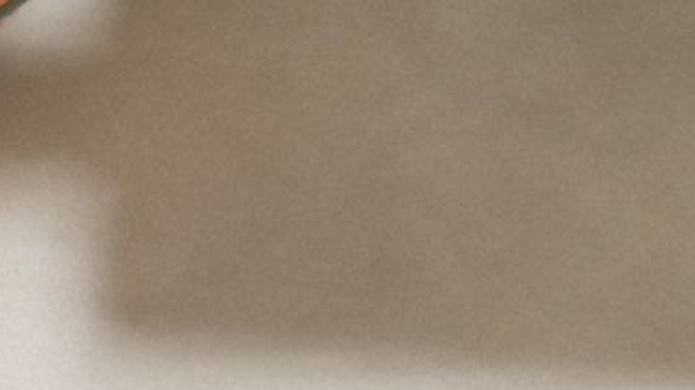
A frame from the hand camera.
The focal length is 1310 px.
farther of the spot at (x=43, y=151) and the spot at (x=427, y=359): the spot at (x=43, y=151)
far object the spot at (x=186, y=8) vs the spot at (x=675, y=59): the spot at (x=186, y=8)
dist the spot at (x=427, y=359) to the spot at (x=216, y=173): 96 millimetres
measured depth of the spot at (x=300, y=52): 363 millimetres
